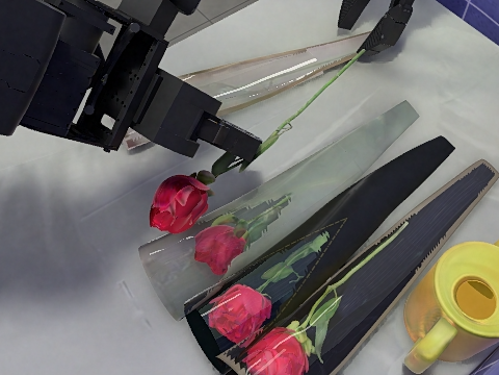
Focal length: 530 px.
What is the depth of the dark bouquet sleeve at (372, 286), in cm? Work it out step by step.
True size ≈ 7.2 cm
Endpoints: (350, 260), (391, 309)
Size in pixels = √((391 − 350)² + (309 − 260)²) = 64 px
Distance = focal length × true size / size in pixels = 530 × 7.2 / 64 = 59.6 cm
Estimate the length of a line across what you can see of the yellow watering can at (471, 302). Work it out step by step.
True size ≈ 10.0 cm
Endpoints: (451, 247), (488, 346)
Size in pixels = √((488 − 451)² + (346 − 247)²) = 106 px
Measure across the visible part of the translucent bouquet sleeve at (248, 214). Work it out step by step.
True size ≈ 36.8 cm
Endpoints: (153, 288), (376, 116)
Size in pixels = √((376 − 153)² + (288 − 116)²) = 282 px
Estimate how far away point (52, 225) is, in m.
0.642
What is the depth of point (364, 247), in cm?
65.3
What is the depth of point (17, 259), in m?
0.617
